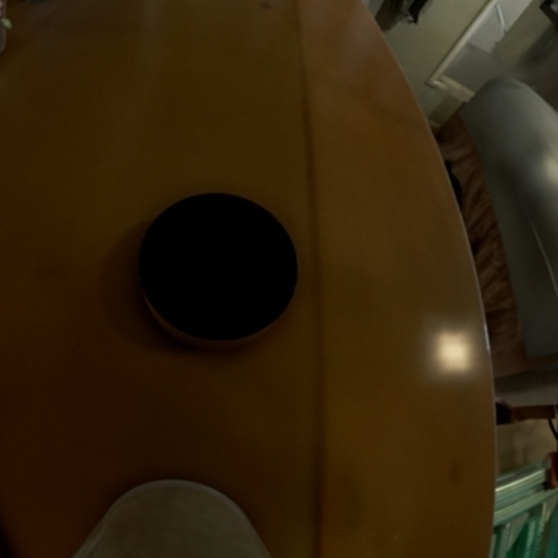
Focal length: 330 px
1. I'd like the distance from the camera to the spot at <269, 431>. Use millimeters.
about 84 mm
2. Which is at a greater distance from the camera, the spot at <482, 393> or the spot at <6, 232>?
the spot at <482, 393>
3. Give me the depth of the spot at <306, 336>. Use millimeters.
about 98 mm
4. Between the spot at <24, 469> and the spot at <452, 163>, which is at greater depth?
the spot at <452, 163>
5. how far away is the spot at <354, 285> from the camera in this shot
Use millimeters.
about 110 mm
